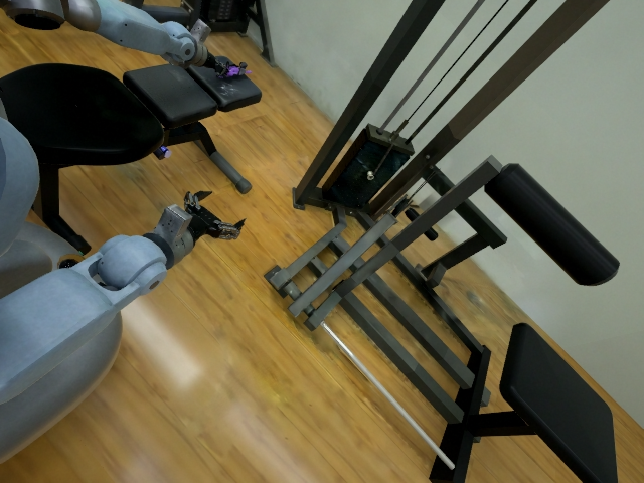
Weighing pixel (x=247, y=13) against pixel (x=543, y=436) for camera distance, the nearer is pixel (x=543, y=436).
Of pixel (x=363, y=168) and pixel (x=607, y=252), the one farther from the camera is pixel (x=363, y=168).
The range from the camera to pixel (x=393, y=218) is 122.2 centimetres.
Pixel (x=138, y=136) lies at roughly 89.1 centimetres from the camera.
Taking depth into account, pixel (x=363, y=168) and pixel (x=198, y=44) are 83.1 centimetres apart.
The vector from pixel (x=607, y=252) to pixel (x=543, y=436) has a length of 57.5 centimetres.
